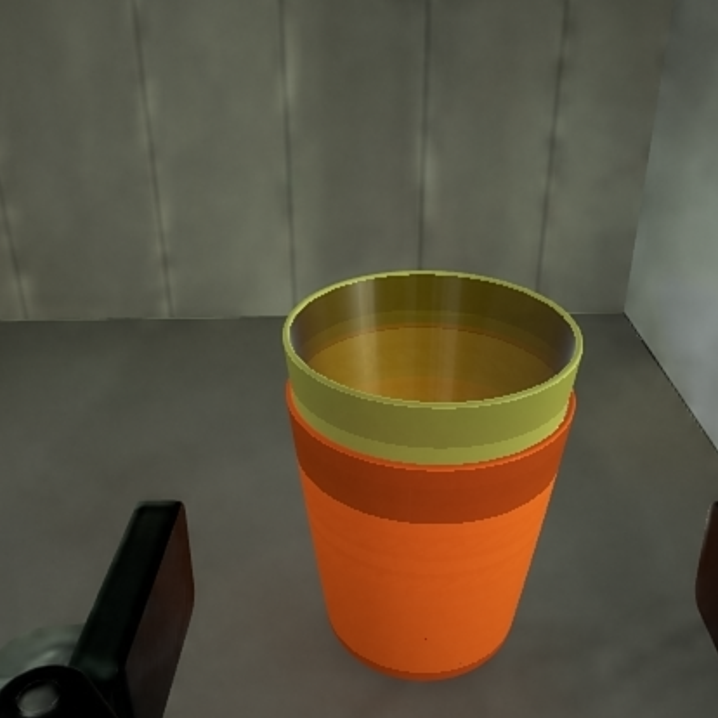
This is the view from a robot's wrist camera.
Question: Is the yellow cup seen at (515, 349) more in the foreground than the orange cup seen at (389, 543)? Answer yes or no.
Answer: no

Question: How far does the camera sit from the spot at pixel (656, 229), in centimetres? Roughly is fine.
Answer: around 43 cm

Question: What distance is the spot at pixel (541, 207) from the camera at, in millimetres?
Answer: around 446 mm

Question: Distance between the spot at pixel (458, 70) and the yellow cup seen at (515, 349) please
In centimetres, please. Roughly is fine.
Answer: around 20 cm

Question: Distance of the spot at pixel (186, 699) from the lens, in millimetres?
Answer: around 250 mm

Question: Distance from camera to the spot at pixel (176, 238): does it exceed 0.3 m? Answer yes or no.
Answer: yes

